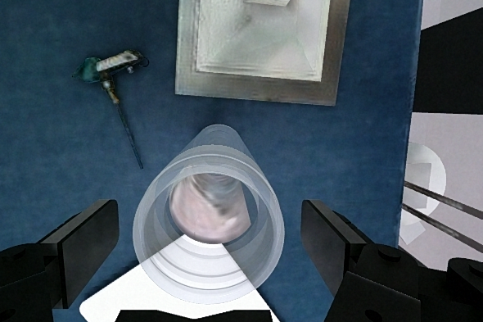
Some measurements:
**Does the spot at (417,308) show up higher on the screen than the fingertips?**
No.

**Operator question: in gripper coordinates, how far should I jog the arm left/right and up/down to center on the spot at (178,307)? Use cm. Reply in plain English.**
The alignment correction needed for the spot at (178,307) in the gripper frame is 4.9 centimetres left and 20.4 centimetres down.

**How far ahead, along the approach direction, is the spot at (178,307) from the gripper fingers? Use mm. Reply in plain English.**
Along the gripper's pointing direction, the spot at (178,307) lies ahead of the fingertips by 161 millimetres.

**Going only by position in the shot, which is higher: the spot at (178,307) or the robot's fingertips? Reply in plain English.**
The robot's fingertips are higher in the shot.

